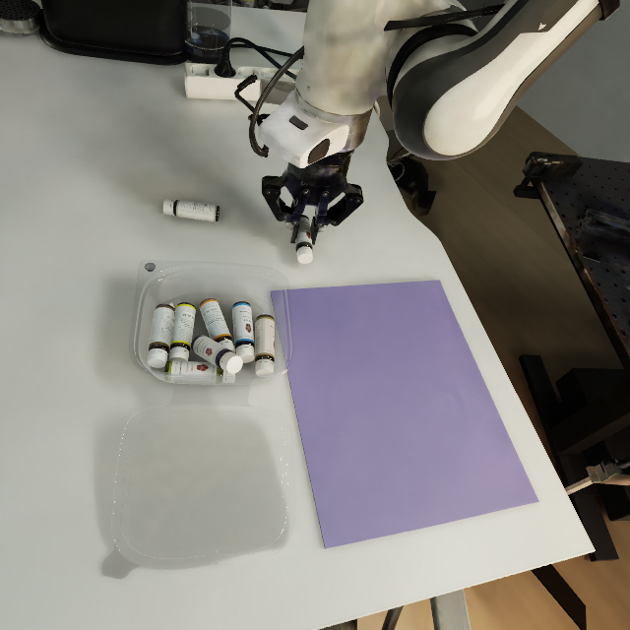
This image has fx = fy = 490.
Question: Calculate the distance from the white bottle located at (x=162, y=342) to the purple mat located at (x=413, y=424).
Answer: 31.2 cm.

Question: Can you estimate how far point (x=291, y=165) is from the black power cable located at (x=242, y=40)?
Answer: 36.9 cm.

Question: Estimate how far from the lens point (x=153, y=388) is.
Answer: 56.0 cm.

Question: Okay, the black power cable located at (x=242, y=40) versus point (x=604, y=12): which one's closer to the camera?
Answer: Point (x=604, y=12).

